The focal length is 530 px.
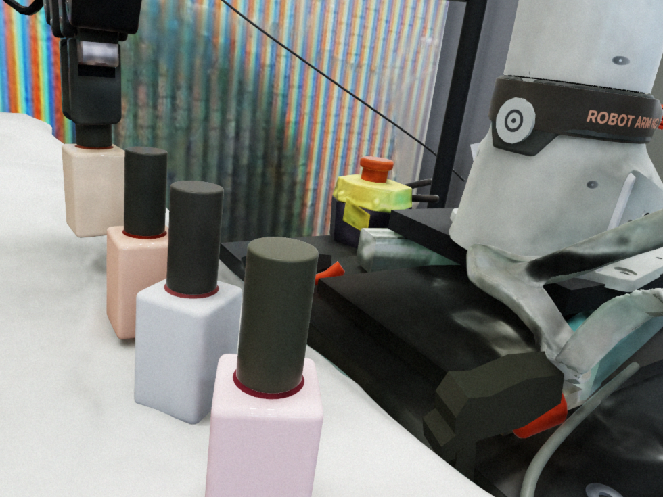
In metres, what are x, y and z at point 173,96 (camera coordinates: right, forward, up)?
(-0.369, 1.243, 0.355)

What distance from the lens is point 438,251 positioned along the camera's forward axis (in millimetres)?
487

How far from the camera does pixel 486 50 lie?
5.531 feet

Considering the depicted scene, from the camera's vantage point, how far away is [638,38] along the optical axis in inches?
14.50

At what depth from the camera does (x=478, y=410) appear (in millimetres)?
265

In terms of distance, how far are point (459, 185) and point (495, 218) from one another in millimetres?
1459

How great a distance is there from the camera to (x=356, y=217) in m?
0.59

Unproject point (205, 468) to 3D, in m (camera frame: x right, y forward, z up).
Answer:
(-0.038, 0.162, -0.067)

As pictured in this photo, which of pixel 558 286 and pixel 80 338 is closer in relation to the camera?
pixel 80 338

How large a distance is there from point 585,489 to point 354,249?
37.3cm

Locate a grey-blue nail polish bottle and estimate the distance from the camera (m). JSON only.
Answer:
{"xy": [170, 380], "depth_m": 0.179}

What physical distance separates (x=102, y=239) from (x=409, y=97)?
134.3 centimetres

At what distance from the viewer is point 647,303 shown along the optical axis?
0.26 m

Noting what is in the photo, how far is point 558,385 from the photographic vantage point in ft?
0.99

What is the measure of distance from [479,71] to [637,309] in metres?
1.57

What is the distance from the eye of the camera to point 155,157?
0.21 m

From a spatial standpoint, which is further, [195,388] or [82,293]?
[82,293]
